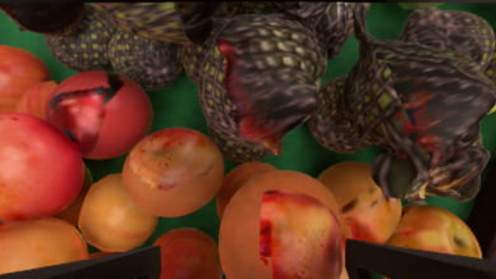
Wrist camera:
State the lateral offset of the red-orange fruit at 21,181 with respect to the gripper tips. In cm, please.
left: 14.2
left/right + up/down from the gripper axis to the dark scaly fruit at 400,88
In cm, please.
right: 7.7 / up: 8.1
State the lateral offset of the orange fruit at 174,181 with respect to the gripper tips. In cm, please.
left: 5.8
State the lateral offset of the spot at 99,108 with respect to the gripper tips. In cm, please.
left: 11.3
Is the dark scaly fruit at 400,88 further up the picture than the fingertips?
yes
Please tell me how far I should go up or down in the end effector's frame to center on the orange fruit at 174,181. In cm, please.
up: 1.9
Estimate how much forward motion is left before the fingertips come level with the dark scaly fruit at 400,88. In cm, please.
1.9
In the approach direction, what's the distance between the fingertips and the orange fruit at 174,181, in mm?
68
